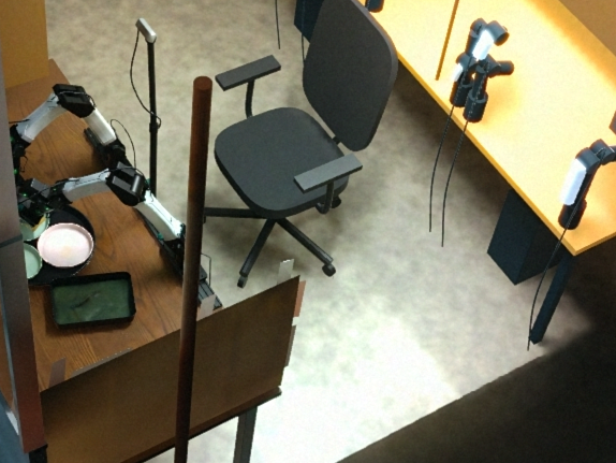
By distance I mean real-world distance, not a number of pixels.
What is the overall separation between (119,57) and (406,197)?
149.5 cm

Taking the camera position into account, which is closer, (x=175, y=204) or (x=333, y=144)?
(x=333, y=144)

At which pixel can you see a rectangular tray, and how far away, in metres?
(84, 308), 4.301 metres

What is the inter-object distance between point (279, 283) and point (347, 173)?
1.23 metres

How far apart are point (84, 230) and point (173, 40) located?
6.306 feet

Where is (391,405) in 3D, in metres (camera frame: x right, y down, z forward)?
(0.321, 0.671, 5.074)

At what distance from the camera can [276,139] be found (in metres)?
5.21

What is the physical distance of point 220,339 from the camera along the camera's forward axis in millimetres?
3760

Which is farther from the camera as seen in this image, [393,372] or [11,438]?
[393,372]

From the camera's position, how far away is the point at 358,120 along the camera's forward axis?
498.4 centimetres

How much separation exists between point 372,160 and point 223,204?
2.365 ft

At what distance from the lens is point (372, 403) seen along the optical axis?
507.1 centimetres

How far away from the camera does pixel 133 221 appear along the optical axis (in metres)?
4.56

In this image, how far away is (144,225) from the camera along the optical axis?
455.4 cm

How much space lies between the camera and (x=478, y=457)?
497.5 cm

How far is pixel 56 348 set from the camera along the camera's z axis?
13.809 ft

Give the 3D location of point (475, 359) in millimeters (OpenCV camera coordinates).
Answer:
(670, 510, 5248)

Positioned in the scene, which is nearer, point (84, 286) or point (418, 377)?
point (84, 286)

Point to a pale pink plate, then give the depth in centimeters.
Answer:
(64,252), 443.6 centimeters
